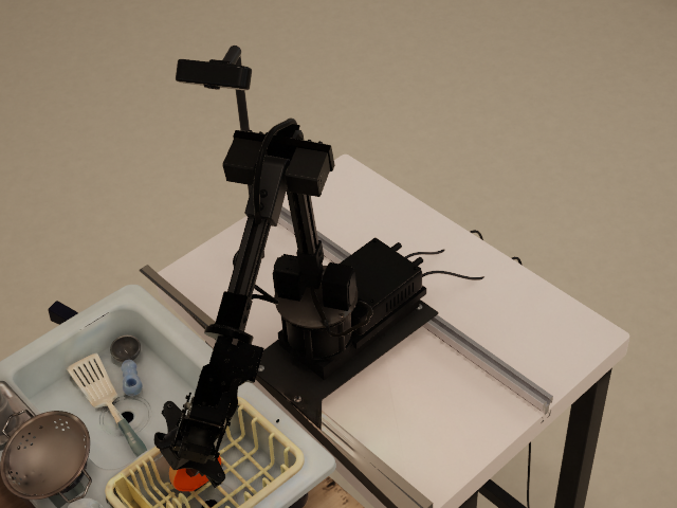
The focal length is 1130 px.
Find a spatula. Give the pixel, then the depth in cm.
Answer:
(104, 392), 138.1 cm

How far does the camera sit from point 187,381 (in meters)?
1.378

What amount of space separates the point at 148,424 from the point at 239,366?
30.5cm

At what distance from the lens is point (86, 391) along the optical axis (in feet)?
4.521

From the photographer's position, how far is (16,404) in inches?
50.79

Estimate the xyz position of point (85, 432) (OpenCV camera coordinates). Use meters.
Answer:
(-0.270, 0.190, 1.208)

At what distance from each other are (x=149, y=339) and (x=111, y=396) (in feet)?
0.282

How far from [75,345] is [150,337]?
9.1 centimetres

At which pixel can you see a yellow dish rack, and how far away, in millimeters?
(279, 482), 1203 millimeters

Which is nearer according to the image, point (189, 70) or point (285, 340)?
point (189, 70)

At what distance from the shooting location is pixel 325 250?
1619mm

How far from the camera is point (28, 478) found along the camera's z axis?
122.2 centimetres

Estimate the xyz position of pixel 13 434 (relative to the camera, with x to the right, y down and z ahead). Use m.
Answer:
(-0.352, 0.195, 1.228)

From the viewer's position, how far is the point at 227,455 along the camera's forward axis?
4.273 feet

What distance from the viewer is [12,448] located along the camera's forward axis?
1226mm

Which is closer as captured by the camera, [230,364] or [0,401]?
[230,364]

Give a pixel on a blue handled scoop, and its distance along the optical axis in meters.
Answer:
[120, 349], 1.425 meters

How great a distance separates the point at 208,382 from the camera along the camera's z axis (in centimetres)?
108.2

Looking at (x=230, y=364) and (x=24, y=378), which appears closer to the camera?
(x=230, y=364)

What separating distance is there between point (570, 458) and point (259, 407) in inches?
24.21

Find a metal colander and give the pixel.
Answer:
(42, 466)
